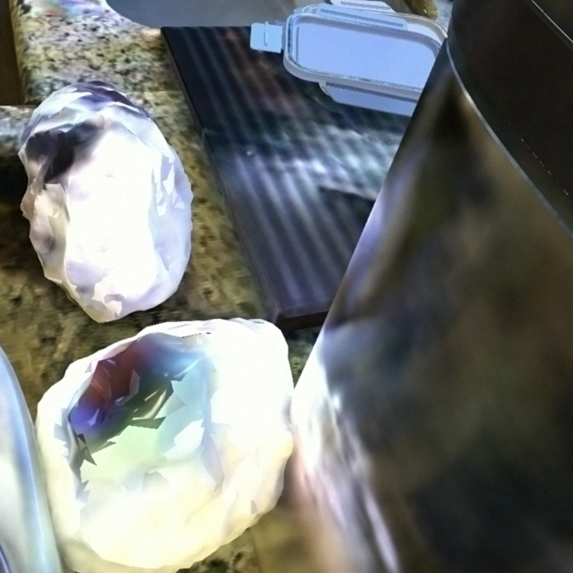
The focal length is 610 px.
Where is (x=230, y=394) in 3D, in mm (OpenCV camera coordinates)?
(-21, 41, 228)

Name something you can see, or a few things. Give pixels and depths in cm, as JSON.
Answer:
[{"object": "container lid", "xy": [390, 64], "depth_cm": 63.6}, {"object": "lumpy bag", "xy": [78, 188], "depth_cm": 33.4}, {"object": "white bag", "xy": [201, 464], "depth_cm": 21.3}]

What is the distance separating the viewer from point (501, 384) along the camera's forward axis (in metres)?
0.123

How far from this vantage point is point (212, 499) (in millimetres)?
232

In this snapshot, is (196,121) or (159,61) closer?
(196,121)

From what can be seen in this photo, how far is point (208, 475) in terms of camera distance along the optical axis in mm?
218

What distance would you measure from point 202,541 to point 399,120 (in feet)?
1.530

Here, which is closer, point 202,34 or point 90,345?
point 90,345

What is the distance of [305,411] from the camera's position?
239mm

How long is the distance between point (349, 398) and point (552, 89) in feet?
0.389

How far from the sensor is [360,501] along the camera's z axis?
0.643 feet

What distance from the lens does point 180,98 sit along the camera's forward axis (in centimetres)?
57.9

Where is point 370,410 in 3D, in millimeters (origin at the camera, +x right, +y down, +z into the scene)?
(25, 37, 181)

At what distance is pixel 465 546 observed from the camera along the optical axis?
0.146 meters

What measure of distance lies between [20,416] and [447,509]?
15.8 centimetres

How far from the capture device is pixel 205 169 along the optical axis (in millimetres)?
521

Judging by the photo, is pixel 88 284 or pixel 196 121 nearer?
pixel 88 284

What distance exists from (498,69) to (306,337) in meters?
0.324
